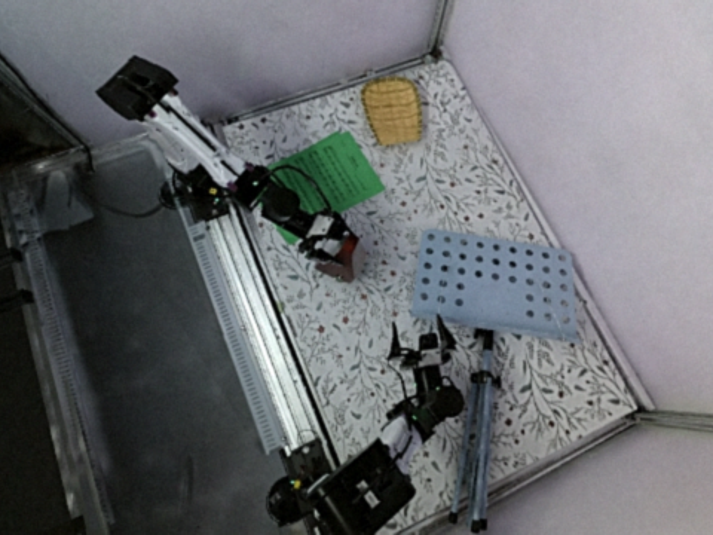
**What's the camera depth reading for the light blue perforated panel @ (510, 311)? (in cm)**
98.2

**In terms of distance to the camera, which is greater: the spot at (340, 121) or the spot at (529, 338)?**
spot at (340, 121)

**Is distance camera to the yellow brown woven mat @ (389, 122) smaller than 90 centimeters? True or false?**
false

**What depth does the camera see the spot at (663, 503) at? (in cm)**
66.6

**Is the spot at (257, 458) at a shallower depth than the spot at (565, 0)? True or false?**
false

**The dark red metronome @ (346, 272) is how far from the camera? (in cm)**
97.9

